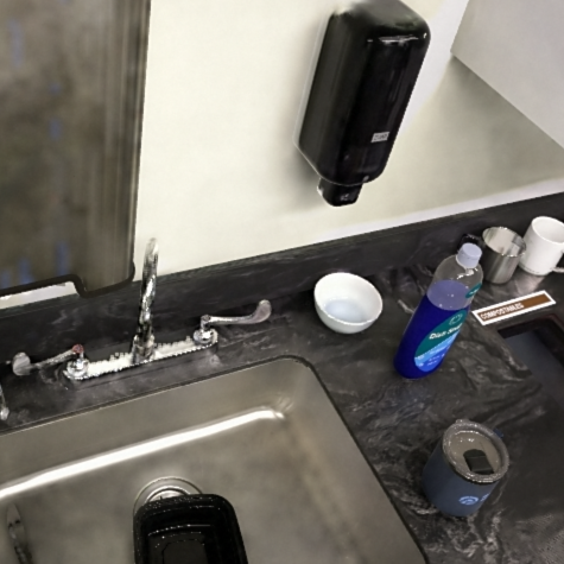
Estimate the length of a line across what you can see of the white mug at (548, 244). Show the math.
Physical span ≈ 11.2 cm
Endpoints: (543, 275), (554, 219)
Apparent span = √((554 - 543)² + (275 - 219)²) = 57 px
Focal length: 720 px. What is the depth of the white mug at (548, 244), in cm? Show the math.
Depth = focal length · physical span / apparent span = 720 · 11.2 / 57 = 141.5 cm
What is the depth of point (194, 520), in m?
1.09
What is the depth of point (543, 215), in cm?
147.4
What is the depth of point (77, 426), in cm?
108.3
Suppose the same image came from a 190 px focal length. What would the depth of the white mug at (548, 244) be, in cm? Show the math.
Depth = focal length · physical span / apparent span = 190 · 11.2 / 57 = 37.3 cm
